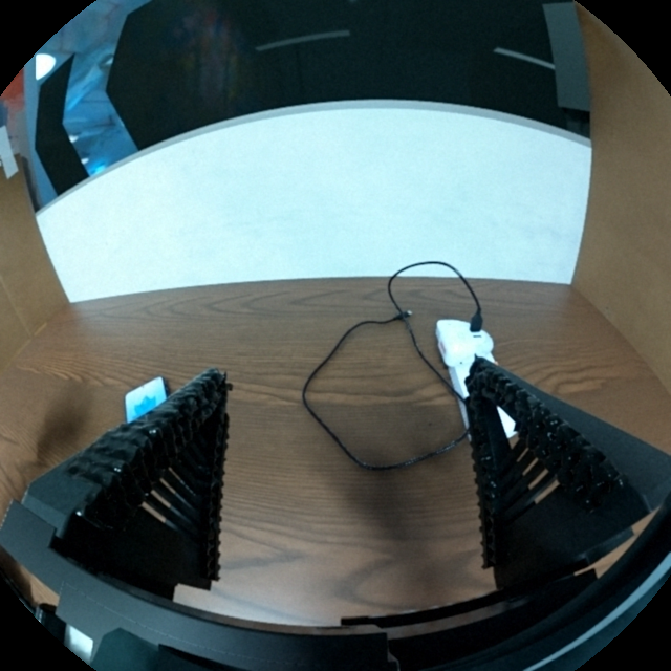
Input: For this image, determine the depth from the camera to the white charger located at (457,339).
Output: 33.1 cm.
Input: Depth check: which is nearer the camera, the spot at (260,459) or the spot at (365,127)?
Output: The spot at (260,459).
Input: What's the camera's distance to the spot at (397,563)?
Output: 18.8 cm.
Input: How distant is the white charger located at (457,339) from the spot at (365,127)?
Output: 40.2 cm.
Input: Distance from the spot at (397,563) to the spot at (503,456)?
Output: 19.6 cm.
